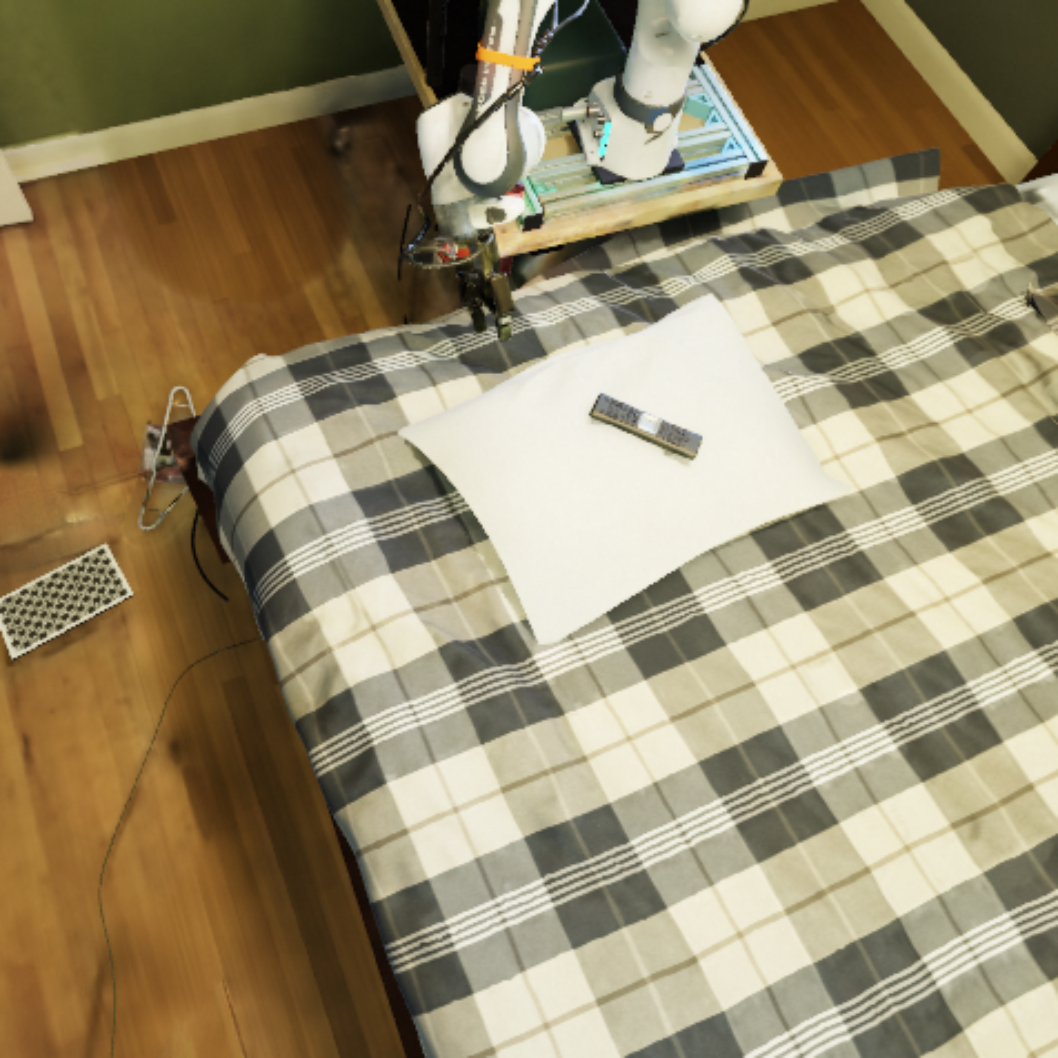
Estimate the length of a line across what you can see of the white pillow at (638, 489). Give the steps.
Real size ~ 42.8 cm
Edge pixels: (567, 351), (678, 566)
Size in pixels = sqrt((678 - 567)**2 + (566 - 351)**2) = 242 px
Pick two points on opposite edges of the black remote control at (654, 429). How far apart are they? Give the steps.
Real size ~ 18.3 cm
Edge pixels: (593, 404), (697, 448)
Size in pixels = sqrt((697 - 593)**2 + (448 - 404)**2) = 113 px
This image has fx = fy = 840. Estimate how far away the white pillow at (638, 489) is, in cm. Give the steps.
Depth = focal length * real size / size in pixels = 840 * 42.8 / 242 = 148.6 cm
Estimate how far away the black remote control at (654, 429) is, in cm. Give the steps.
Depth = focal length * real size / size in pixels = 840 * 18.3 / 113 = 136.0 cm
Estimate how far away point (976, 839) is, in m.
1.261
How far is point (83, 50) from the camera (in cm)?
223.6
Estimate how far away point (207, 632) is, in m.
2.004
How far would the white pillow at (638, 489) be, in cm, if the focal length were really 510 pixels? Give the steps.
Depth = focal length * real size / size in pixels = 510 * 42.8 / 242 = 90.2 cm
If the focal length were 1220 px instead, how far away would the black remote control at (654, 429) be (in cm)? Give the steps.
Depth = focal length * real size / size in pixels = 1220 * 18.3 / 113 = 197.6 cm
